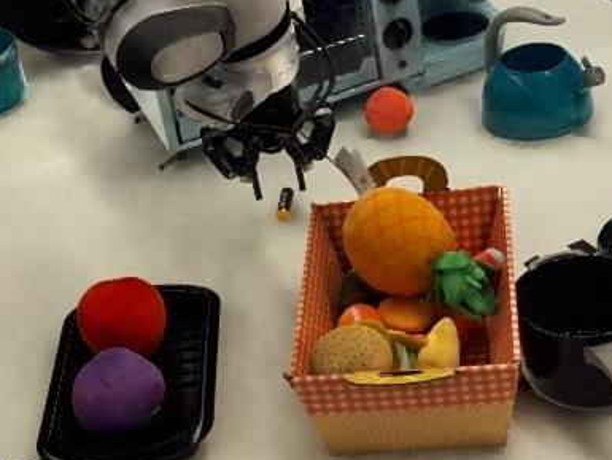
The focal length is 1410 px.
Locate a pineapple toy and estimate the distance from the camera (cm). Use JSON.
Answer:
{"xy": [385, 242], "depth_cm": 119.6}

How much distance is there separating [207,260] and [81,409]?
11.70 inches

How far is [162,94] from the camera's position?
1550 mm

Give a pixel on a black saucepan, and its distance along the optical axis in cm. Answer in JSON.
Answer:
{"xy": [611, 352], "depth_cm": 111.0}

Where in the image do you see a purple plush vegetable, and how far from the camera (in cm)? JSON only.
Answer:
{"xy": [129, 390], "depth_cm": 119.1}

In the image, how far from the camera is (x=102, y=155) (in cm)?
168.0

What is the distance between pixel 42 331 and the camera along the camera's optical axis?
1.385 metres

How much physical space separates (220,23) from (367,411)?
360 mm

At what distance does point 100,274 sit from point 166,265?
70 mm

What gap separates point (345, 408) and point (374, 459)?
6.4 centimetres

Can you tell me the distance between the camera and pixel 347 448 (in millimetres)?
1158

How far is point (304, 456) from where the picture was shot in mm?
1175

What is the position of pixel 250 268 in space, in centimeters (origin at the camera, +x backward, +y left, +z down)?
(-142.3, 5.7, 3.9)

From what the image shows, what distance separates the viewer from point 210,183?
5.183ft

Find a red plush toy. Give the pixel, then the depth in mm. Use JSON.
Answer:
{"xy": [143, 323], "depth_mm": 1269}

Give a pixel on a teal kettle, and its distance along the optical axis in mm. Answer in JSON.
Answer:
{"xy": [511, 104], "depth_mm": 1534}

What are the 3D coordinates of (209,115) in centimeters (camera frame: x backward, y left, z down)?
(-127.7, 8.9, -10.4)

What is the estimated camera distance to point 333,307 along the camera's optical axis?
1269mm

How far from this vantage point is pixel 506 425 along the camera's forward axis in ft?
3.700
